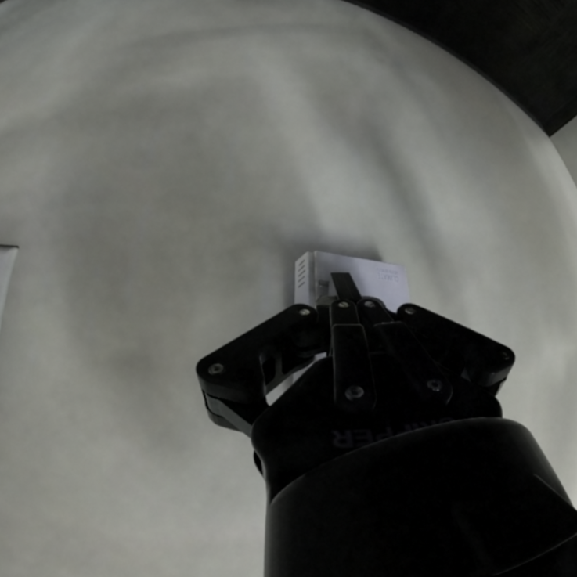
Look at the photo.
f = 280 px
In this picture, how far from the camera is the point at (x=217, y=75), in millimeters? Leave out the unit.
=> 252
The point at (x=164, y=304) — depth, in millimeters? Leave out the unit.
=> 171
Looking at this photo, what's the depth of the point at (x=336, y=341), in millimeters? Leave out the unit.
=> 96
Am I right that the point at (x=111, y=239) is closer to the camera than the point at (x=448, y=201), or not?
=> yes
